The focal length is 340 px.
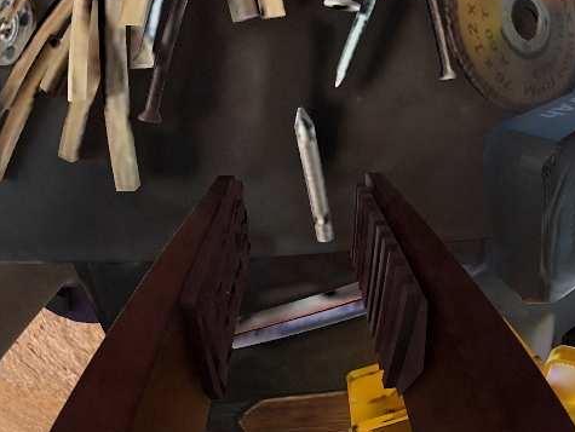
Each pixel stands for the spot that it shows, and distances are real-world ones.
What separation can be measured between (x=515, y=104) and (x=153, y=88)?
13.2cm

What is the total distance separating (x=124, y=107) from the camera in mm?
103

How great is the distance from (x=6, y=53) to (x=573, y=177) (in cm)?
21.7

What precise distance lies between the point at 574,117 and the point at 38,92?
20.0 cm

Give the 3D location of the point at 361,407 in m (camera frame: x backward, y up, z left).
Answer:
(-0.148, -0.095, -0.037)

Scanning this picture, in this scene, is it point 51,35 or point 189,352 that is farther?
point 51,35

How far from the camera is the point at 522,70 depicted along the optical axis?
100mm

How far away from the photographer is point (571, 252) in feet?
0.33

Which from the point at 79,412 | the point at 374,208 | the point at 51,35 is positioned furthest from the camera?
the point at 51,35

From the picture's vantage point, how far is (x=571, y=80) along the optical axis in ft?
0.33

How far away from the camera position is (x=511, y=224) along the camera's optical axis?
111 mm

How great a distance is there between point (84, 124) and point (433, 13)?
13.2 centimetres

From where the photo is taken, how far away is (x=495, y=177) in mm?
110

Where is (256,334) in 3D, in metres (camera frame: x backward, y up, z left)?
(-0.152, -0.056, 0.015)

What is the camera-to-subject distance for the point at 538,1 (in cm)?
8.7

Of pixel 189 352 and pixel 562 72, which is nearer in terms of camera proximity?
pixel 189 352

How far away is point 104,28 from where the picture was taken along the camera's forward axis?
0.293 ft
